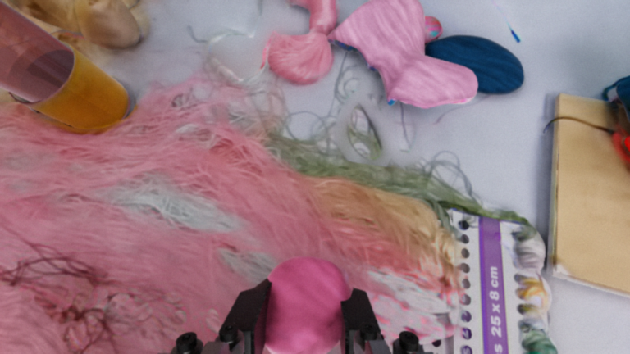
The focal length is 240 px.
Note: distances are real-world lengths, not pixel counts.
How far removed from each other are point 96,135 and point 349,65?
1.071ft

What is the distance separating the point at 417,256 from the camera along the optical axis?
221 mm

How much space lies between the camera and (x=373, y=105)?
0.995ft

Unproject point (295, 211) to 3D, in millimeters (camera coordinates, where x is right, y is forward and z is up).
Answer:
(-19, 239, -33)

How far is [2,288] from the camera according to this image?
0.227 m

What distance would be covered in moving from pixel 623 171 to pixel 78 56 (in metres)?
0.580

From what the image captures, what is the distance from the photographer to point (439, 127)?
0.953ft

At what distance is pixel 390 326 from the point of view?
0.208 m

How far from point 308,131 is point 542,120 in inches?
10.86

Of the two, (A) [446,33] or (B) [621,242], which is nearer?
(B) [621,242]

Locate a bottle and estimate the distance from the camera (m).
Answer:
[51,78], 0.236 m

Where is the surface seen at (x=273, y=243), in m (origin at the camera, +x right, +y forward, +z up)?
(-0.038, 0.226, -0.062)

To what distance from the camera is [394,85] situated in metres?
0.269

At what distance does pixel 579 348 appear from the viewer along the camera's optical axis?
22.5 cm

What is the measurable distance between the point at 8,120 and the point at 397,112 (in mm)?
487

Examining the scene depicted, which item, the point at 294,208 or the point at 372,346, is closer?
the point at 372,346

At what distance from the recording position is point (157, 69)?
33.7 centimetres

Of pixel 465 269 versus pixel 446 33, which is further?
pixel 446 33
